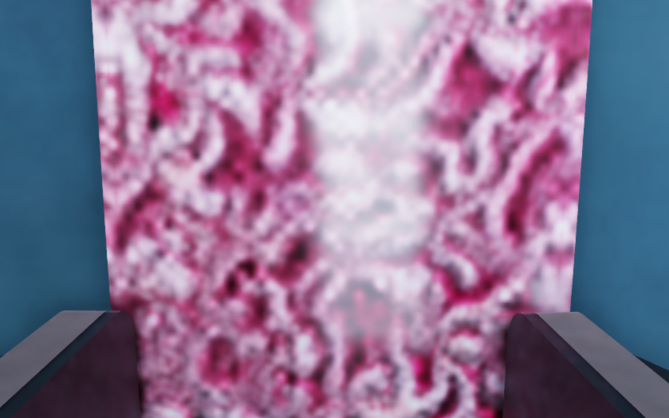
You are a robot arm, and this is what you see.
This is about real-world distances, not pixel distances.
What's the straight distance from point (61,314) over to point (383,57)? Tell me briefly.
=> Somewhere around 1.8 in.
What's the straight distance from point (101,56) over to point (298,396)? Tell me briefly.
=> Somewhere around 1.8 in.
What's the straight distance from point (248,402) over to point (427,143)? Tell me briefly.
=> Somewhere around 1.5 in.
Can you tell how far point (427,143) is from the camera? Tell me briefly.
=> It's about 2.8 in away.
Need depth of point (248,402) from the camera. Tell me briefly.
=> Point (248,402) sits about 3.0 in away.
